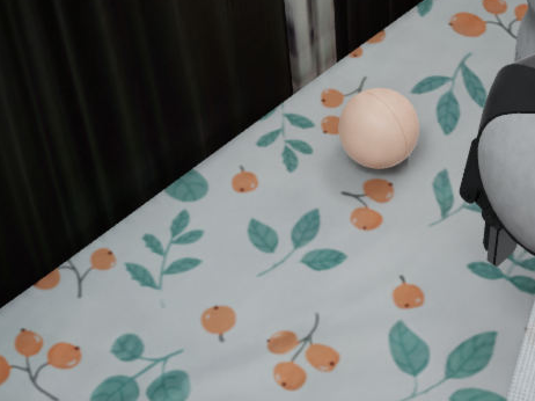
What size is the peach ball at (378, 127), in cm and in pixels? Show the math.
Real size ≈ 6.0 cm
Edges: (350, 156), (407, 99)
Apparent size = sqrt((407 - 350)^2 + (156 - 99)^2) = 81 px
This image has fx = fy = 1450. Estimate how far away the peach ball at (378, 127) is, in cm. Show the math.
Depth = focal length * real size / apparent size = 1450 * 6.0 / 81 = 107.4 cm
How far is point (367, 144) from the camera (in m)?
1.06
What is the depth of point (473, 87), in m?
1.16
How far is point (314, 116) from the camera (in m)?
1.14
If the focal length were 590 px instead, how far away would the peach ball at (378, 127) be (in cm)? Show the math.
Depth = focal length * real size / apparent size = 590 * 6.0 / 81 = 43.7 cm
